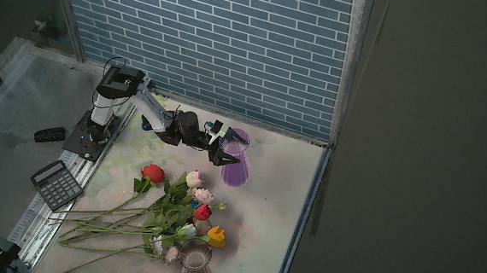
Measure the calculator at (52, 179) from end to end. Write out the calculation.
Real size ≈ 15.0 cm
Opposite edges: (44, 167), (68, 202)
Apparent size = √((68 - 44)² + (202 - 167)²) = 42 px
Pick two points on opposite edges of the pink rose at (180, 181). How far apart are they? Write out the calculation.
Real size ≈ 13.6 cm
Opposite edges: (164, 186), (203, 176)
Apparent size = √((203 - 164)² + (186 - 176)²) = 40 px
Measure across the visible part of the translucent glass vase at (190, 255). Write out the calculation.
Real size ≈ 9.6 cm
Opposite edges: (177, 255), (211, 255)
Apparent size = 211 - 177 = 34 px
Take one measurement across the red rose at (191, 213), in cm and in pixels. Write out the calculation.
Real size ≈ 10.0 cm
Opposite edges: (179, 216), (210, 209)
Apparent size = √((210 - 179)² + (216 - 209)²) = 32 px
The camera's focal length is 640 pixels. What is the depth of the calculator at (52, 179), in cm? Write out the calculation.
Distance = focal length × real size / apparent size = 640 × 15.0 / 42 = 228.6 cm
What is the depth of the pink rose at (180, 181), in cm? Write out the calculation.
Distance = focal length × real size / apparent size = 640 × 13.6 / 40 = 217.6 cm
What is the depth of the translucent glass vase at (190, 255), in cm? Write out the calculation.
Distance = focal length × real size / apparent size = 640 × 9.6 / 34 = 180.7 cm
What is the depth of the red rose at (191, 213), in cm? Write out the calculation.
Distance = focal length × real size / apparent size = 640 × 10.0 / 32 = 200.0 cm
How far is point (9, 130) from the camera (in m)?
2.309
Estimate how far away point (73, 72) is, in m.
2.490
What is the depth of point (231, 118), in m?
2.416
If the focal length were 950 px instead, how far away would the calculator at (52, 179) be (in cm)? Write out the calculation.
Distance = focal length × real size / apparent size = 950 × 15.0 / 42 = 339.3 cm
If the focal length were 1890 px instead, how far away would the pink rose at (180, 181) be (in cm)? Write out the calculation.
Distance = focal length × real size / apparent size = 1890 × 13.6 / 40 = 642.6 cm
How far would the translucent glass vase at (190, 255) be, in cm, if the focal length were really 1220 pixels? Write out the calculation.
Distance = focal length × real size / apparent size = 1220 × 9.6 / 34 = 344.5 cm
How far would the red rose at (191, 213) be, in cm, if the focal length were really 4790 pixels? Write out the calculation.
Distance = focal length × real size / apparent size = 4790 × 10.0 / 32 = 1496.9 cm
